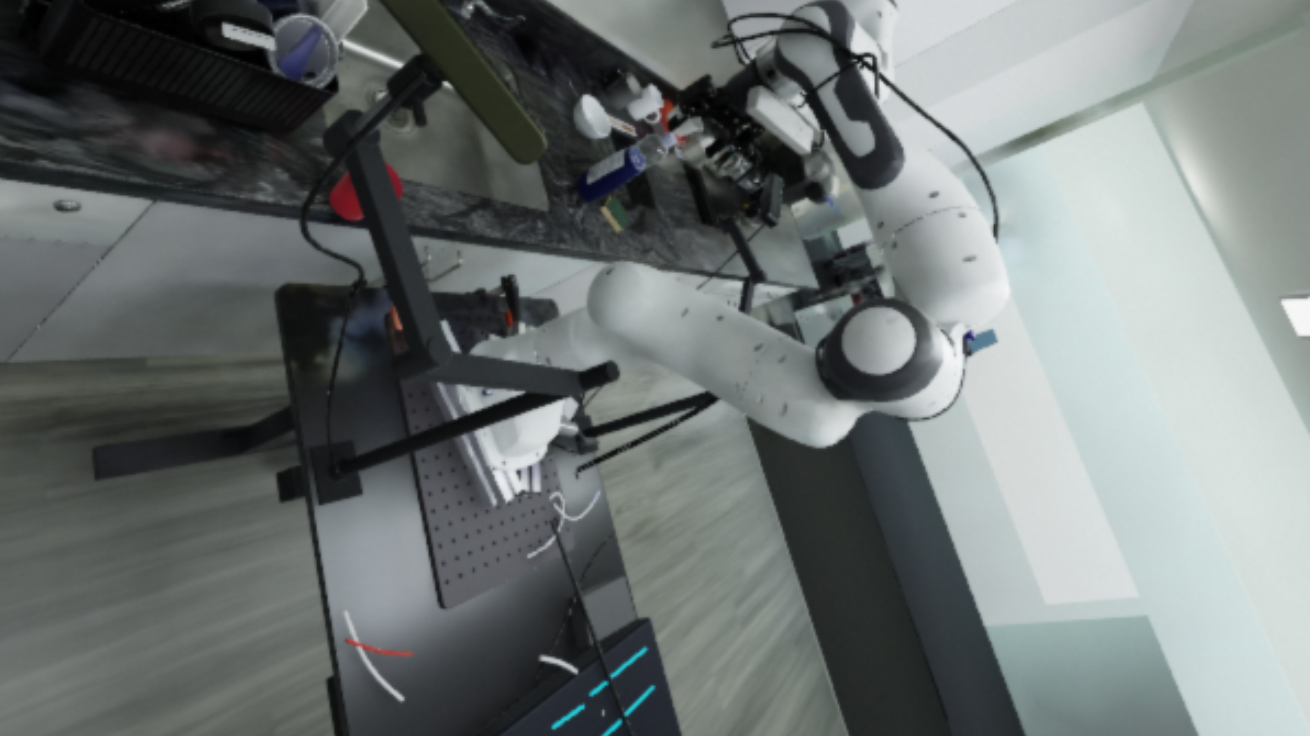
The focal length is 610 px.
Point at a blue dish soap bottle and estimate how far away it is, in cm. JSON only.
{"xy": [590, 192], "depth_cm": 146.2}
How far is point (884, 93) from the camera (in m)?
0.79
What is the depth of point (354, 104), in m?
1.21
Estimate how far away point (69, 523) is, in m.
1.21
